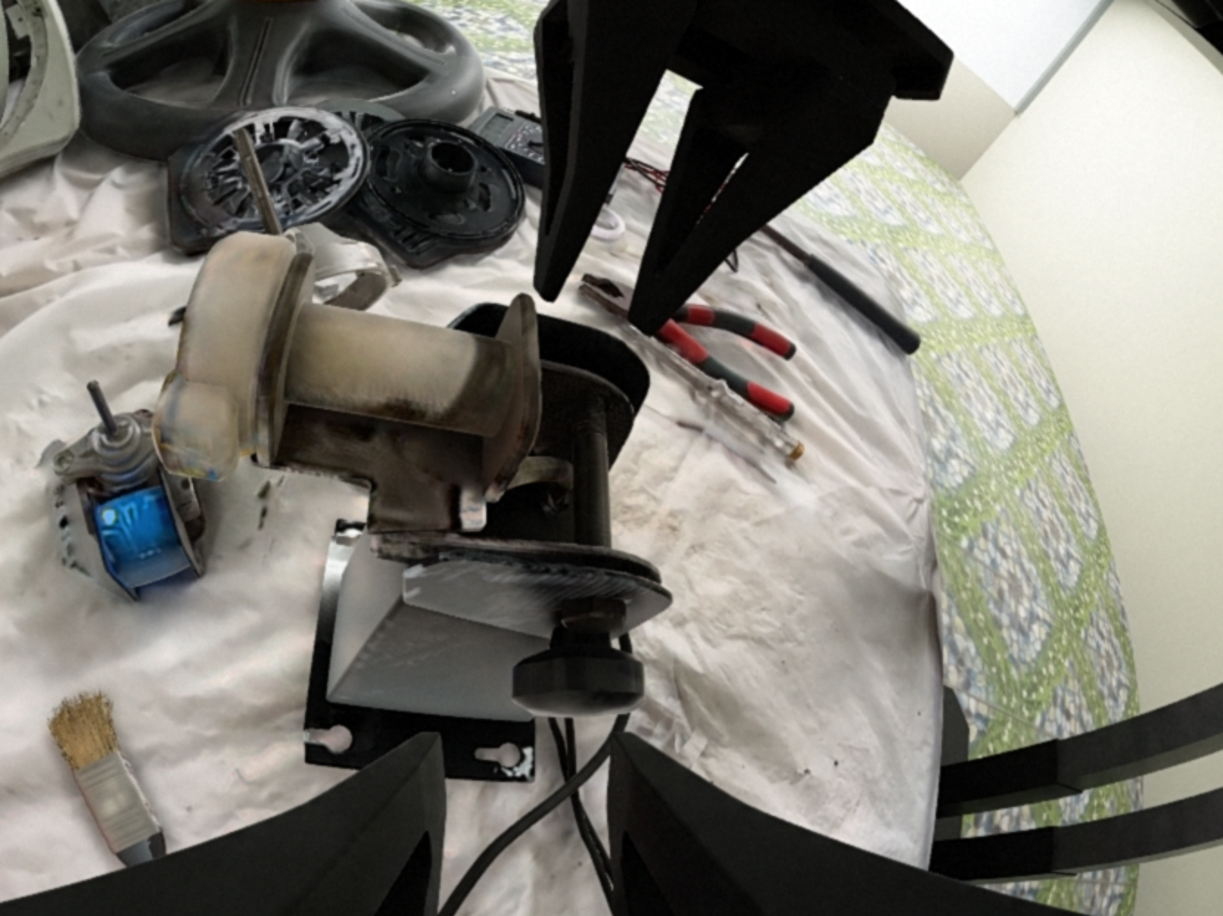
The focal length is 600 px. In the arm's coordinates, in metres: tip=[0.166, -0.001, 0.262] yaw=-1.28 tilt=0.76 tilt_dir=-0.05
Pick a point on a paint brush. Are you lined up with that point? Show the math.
Paint brush: pixel (84, 740)
Spot straight below the gripper: (402, 778)
Error right in the picture ≈ -0.130 m
Error up in the picture ≈ -0.005 m (measured in the arm's xy plane; from this camera angle, the point appears above the landing spot)
Picture right, in the arm's axes = (cos(yaw), sin(yaw)) = (cos(-1.28), sin(-1.28)) = (0.287, -0.958)
Picture up, in the arm's axes = (-sin(yaw), cos(yaw)) = (0.958, 0.287)
Move = error right · picture right + error up · picture up = -0.130 · (0.287, -0.958) + (-0.005) · (0.958, 0.287) = (-0.042, 0.123) m
New position = tip + move = (0.166, -0.001) + (-0.042, 0.123) = (0.124, 0.122) m
Length of the move = √((-0.042)² + 0.123²) = 0.130 m
Lined up (within 0.02 m)? 0.130 ≥ 0.02, so no
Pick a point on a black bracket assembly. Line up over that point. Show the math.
Black bracket assembly: pixel (389, 661)
Spot straight below the gripper: (402, 778)
Error right in the picture ≈ -0.014 m
Error up in the picture ≈ 0.034 m
Picture right, in the arm's axes = (cos(yaw), sin(yaw)) = (cos(-1.28), sin(-1.28)) = (0.287, -0.958)
Picture up, in the arm's axes = (-sin(yaw), cos(yaw)) = (0.958, 0.287)
Move = error right · picture right + error up · picture up = -0.014 · (0.287, -0.958) + 0.034 · (0.958, 0.287) = (0.029, 0.023) m
New position = tip + move = (0.166, -0.001) + (0.029, 0.023) = (0.195, 0.022) m
Length of the move = √(0.029² + 0.023²) = 0.037 m
Lined up to begin with (within 0.02 m)? 0.037 ≥ 0.02, so no
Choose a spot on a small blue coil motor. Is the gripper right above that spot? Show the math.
Small blue coil motor: pixel (139, 539)
Spot straight below the gripper: (402, 778)
Error right in the picture ≈ -0.114 m
Error up in the picture ≈ 0.074 m
Picture right, in the arm's axes = (cos(yaw), sin(yaw)) = (cos(-1.28), sin(-1.28)) = (0.287, -0.958)
Picture up, in the arm's axes = (-sin(yaw), cos(yaw)) = (0.958, 0.287)
Move = error right · picture right + error up · picture up = -0.114 · (0.287, -0.958) + 0.074 · (0.958, 0.287) = (0.038, 0.130) m
New position = tip + move = (0.166, -0.001) + (0.038, 0.130) = (0.204, 0.129) m
Length of the move = √(0.038² + 0.130²) = 0.135 m
Lined up (within 0.02 m)? 0.135 ≥ 0.02, so no
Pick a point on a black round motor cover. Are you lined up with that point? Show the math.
Black round motor cover: pixel (478, 199)
Spot straight below the gripper: (402, 778)
Error right in the picture ≈ 0.012 m
Error up in the picture ≈ 0.351 m
Picture right, in the arm's axes = (cos(yaw), sin(yaw)) = (cos(-1.28), sin(-1.28)) = (0.287, -0.958)
Picture up, in the arm's axes = (-sin(yaw), cos(yaw)) = (0.958, 0.287)
Move = error right · picture right + error up · picture up = 0.012 · (0.287, -0.958) + 0.351 · (0.958, 0.287) = (0.340, 0.089) m
New position = tip + move = (0.166, -0.001) + (0.340, 0.089) = (0.506, 0.088) m
Length of the move = √(0.340² + 0.089²) = 0.351 m
Lined up (within 0.02 m)? 0.351 ≥ 0.02, so no
